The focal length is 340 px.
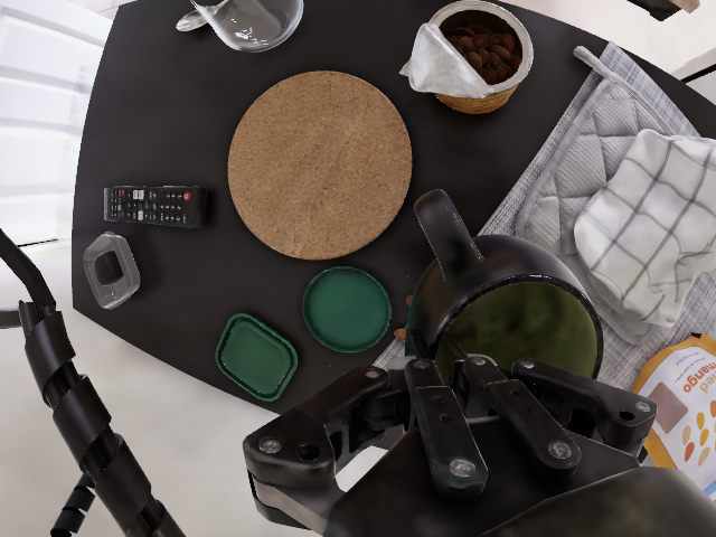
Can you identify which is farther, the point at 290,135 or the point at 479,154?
the point at 290,135

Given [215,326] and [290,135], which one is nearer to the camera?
[290,135]

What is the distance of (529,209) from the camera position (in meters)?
0.27

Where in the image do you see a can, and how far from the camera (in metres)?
[434,56], 0.209 metres

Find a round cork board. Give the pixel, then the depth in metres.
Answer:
(338, 194), 0.304 metres

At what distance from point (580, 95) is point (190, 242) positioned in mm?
437

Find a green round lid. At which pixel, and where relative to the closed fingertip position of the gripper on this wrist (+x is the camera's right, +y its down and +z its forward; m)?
(347, 319), offset (-0.044, 0.011, 0.167)

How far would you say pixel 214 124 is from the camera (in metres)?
0.33

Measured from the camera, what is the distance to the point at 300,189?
310mm

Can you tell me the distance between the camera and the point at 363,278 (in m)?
0.32

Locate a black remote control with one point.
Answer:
(176,210)

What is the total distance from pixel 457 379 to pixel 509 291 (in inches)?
4.90

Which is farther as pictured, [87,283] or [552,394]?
[87,283]

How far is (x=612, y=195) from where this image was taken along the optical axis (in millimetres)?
237

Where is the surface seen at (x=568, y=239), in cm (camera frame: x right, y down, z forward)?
(19.1, -2.6, 26.8)

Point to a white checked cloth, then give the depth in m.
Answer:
[644,201], 0.213 m

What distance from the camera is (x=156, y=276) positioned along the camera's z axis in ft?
1.24

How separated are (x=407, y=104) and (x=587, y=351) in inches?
9.85

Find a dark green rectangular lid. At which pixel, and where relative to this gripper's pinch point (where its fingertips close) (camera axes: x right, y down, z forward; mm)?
[266, 366], offset (-135, 70, 196)

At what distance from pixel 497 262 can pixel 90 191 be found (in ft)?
1.72

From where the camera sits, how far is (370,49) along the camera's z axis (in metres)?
0.28

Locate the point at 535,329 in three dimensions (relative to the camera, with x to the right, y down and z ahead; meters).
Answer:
(0.125, 0.043, 0.216)

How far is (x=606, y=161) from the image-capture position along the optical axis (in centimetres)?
24.5
